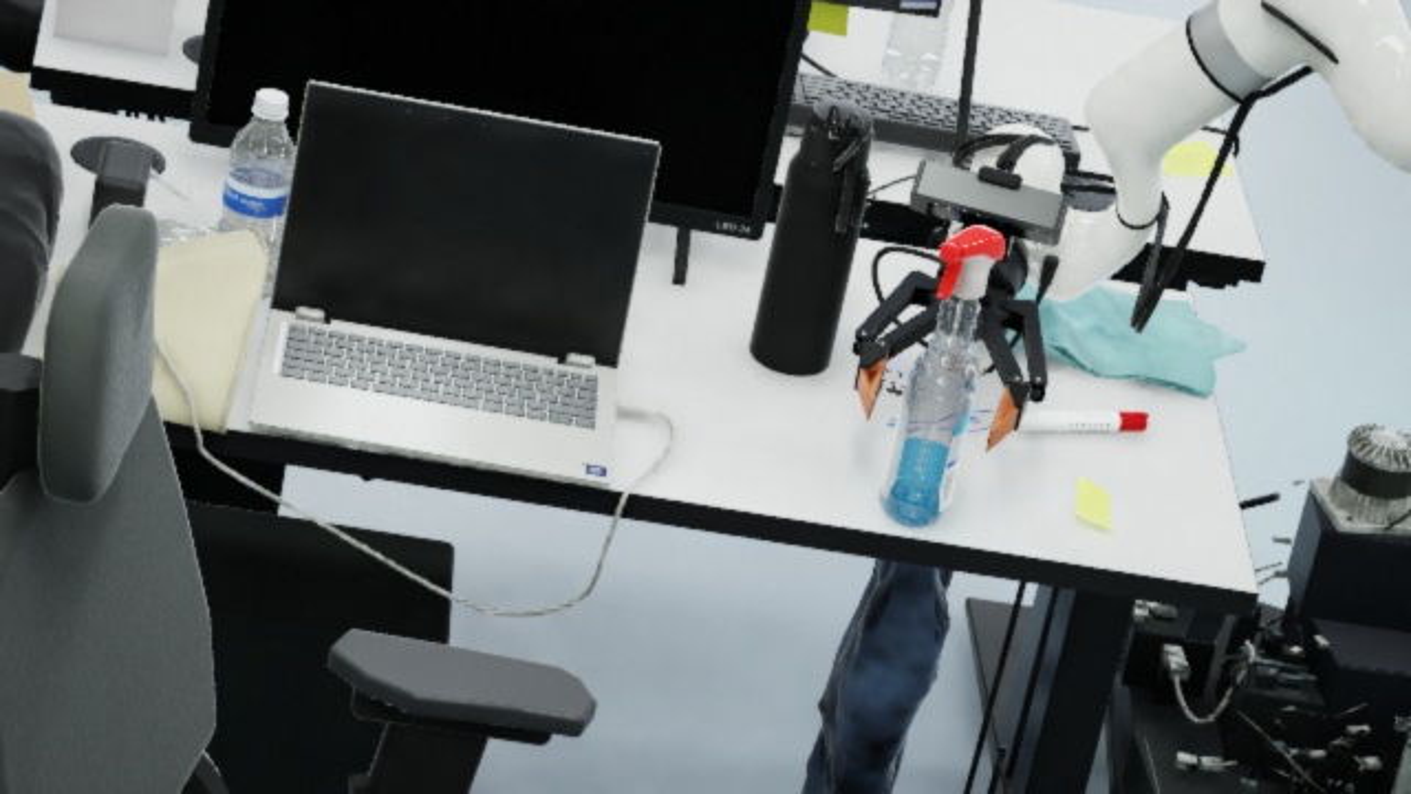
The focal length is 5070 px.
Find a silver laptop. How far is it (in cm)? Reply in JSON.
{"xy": [453, 296], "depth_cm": 457.6}
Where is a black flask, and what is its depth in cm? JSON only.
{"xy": [832, 146], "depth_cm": 458.2}
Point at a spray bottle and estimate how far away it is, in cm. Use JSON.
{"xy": [931, 437], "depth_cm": 441.4}
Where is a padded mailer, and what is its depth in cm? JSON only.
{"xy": [208, 285], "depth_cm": 444.3}
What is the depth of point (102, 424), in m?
3.597
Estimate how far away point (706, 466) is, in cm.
449.4
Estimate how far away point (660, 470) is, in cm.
447.0
